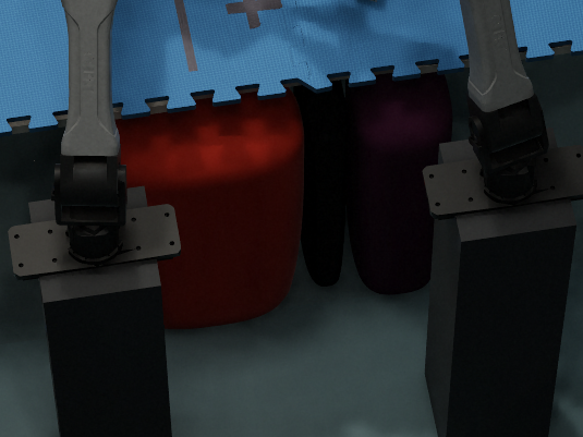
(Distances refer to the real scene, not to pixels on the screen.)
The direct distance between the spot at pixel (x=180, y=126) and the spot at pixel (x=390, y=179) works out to 29 centimetres.
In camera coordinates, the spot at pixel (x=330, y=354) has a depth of 460 centimetres.
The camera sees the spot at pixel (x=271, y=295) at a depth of 458 centimetres.
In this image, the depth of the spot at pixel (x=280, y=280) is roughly 455 centimetres.
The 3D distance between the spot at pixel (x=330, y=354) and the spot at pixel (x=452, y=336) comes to 41 centimetres.
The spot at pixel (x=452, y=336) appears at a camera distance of 422 centimetres.
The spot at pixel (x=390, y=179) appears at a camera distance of 436 centimetres.
